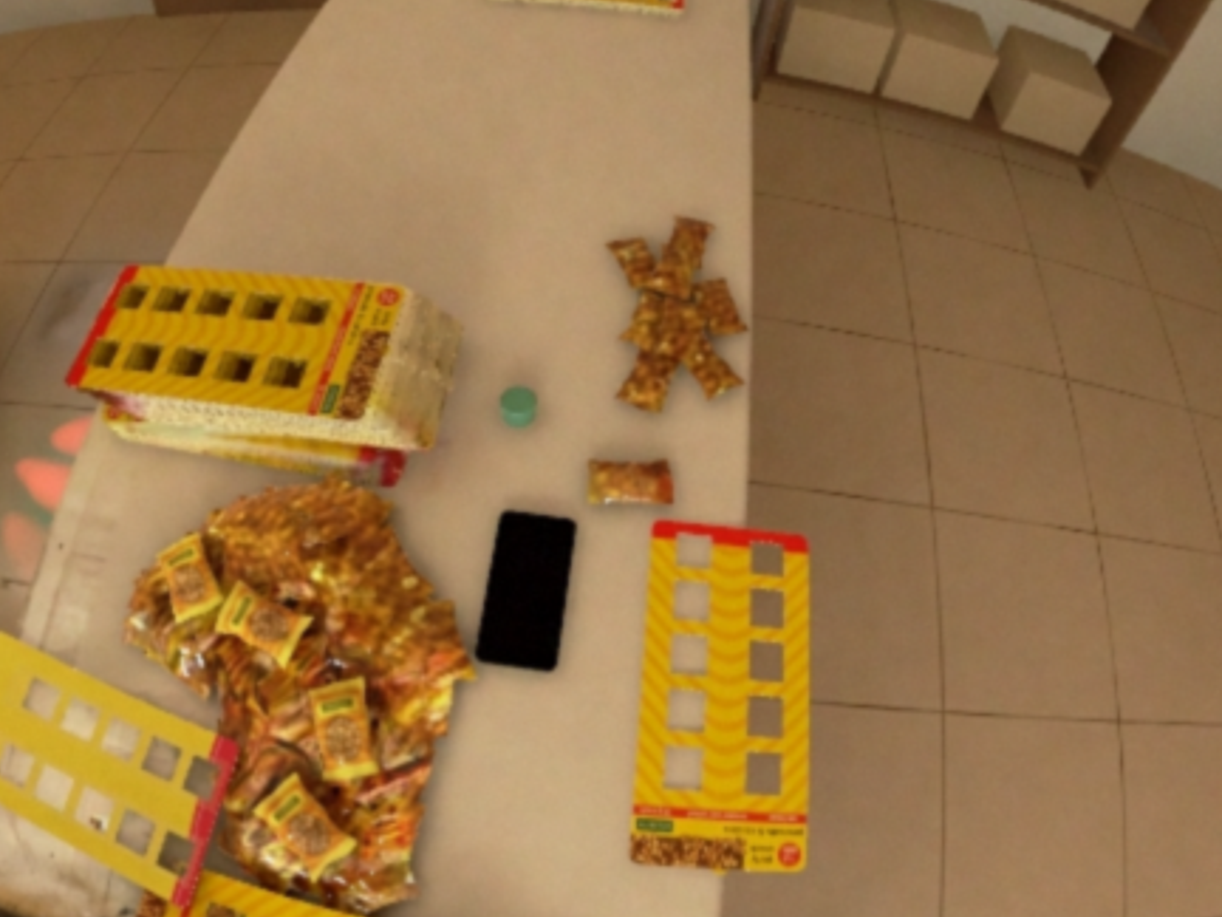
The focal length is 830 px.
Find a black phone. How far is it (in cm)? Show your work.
Position in the image: (524, 604)
Endpoints: (487, 585), (568, 596)
Size in the image = √((568 − 487)² + (596 − 585)²) = 82 px
True size ≈ 7.7 cm
Depth = focal length × true size / size in the image = 830 × 7.7 / 82 = 77.9 cm
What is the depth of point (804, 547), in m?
0.832
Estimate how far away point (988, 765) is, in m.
1.505
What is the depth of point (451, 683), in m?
0.731
